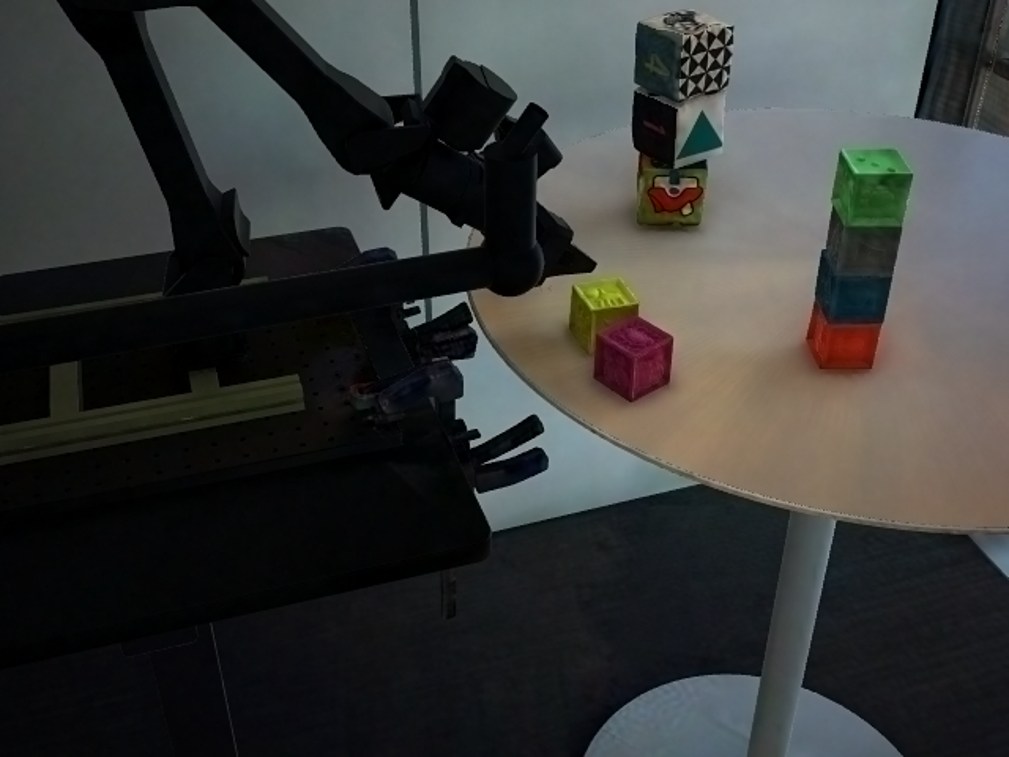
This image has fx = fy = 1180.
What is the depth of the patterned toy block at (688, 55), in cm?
131.5
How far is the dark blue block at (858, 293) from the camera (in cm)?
121.3
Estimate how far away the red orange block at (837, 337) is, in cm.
124.6
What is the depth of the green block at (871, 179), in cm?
113.3
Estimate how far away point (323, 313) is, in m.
0.60
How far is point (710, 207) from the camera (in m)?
1.48
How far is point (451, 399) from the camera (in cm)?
110.8
